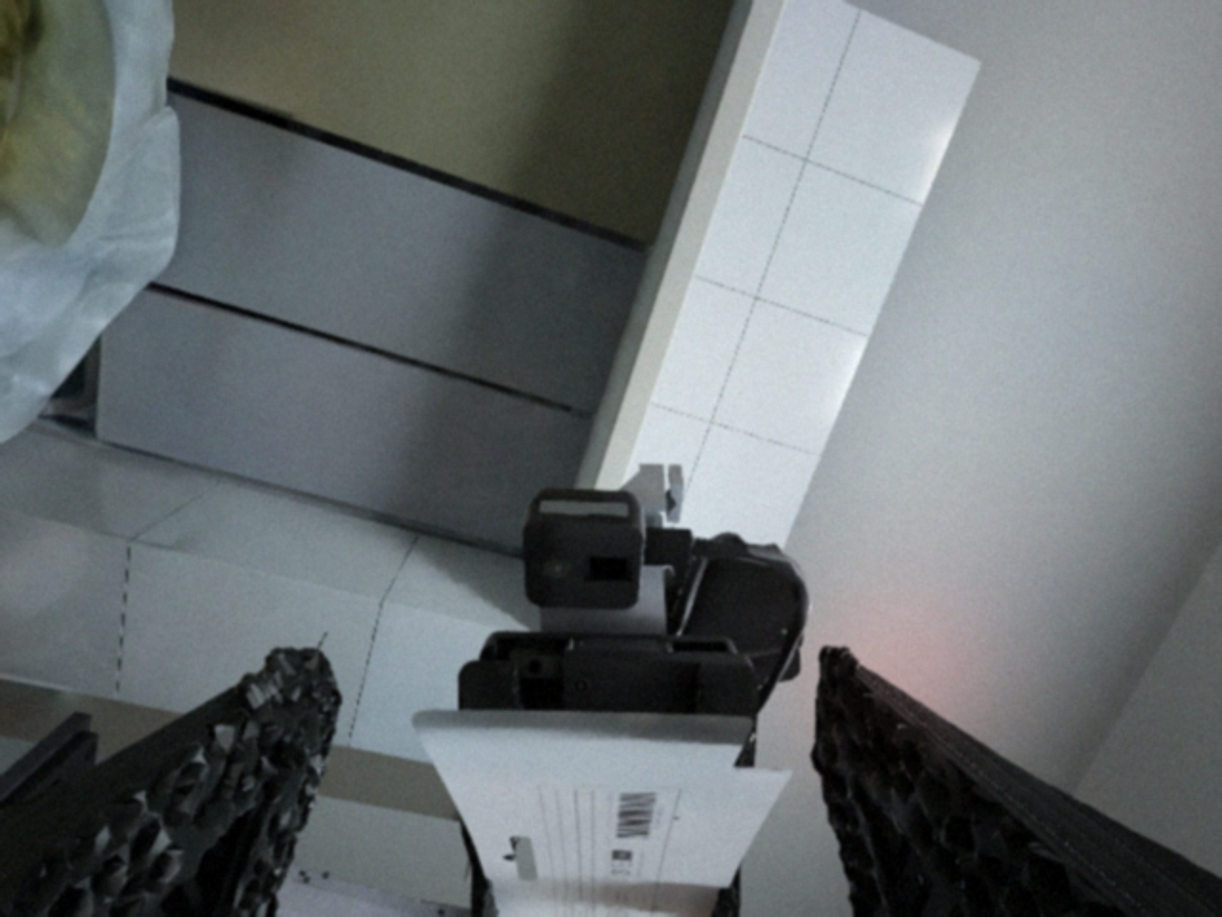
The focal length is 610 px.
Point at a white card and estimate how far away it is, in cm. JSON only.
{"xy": [655, 847], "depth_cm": 14.0}
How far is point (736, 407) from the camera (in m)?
1.48
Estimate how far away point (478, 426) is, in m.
0.85
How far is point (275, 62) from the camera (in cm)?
69.4
